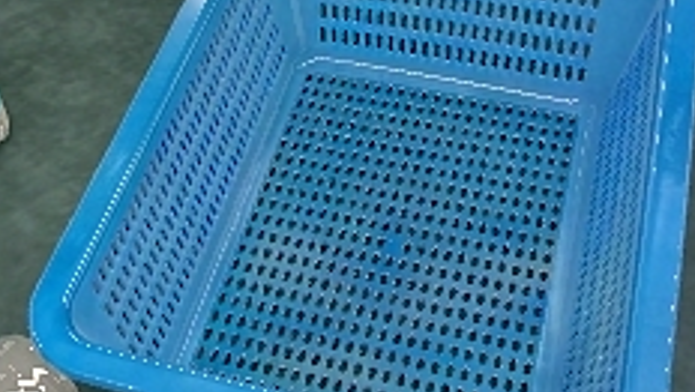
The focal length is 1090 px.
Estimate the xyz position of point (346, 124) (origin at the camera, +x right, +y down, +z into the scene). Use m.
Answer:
(-0.001, -0.044, 0.667)

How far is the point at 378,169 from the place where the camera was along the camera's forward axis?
64.3cm

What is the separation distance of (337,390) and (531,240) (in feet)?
0.464

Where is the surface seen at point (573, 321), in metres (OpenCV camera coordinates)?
(0.112, 0.063, 0.559)

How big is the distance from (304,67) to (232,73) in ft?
0.297

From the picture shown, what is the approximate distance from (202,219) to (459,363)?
15.6 centimetres

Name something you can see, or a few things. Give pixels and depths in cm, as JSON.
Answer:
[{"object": "blue basket", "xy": [642, 219], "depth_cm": 49.7}]

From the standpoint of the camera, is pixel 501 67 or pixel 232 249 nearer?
pixel 232 249

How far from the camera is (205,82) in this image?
1.921 feet

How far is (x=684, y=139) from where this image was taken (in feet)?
1.725

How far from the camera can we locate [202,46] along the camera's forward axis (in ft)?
1.902

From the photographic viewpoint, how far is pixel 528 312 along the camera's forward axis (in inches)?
22.79

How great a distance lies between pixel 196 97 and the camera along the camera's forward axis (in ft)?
1.890

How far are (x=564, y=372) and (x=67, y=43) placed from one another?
0.394 metres

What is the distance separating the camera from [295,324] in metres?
0.572

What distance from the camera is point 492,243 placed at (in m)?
0.613
